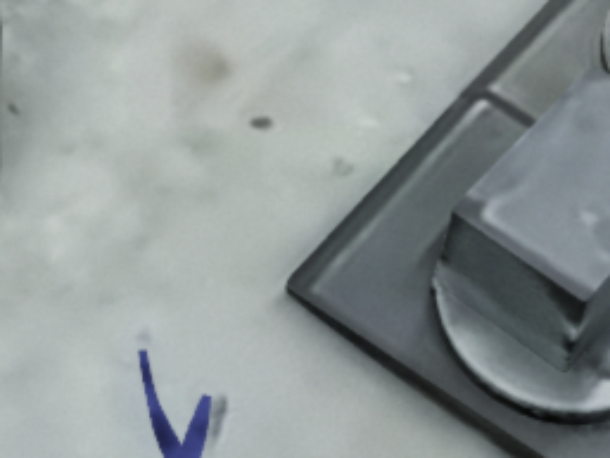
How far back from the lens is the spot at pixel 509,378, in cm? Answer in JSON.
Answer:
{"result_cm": 51.5}
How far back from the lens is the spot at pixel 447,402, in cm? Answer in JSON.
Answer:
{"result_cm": 52.0}
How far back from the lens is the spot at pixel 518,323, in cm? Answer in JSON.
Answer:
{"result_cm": 51.5}
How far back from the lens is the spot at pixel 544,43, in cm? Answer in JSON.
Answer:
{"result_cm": 55.7}
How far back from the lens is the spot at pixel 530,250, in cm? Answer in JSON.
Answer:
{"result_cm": 50.2}
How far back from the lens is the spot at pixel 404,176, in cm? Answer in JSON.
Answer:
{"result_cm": 54.0}
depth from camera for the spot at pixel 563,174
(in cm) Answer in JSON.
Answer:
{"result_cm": 51.0}
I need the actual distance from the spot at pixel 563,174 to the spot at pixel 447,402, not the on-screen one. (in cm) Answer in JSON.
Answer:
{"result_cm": 4.1}
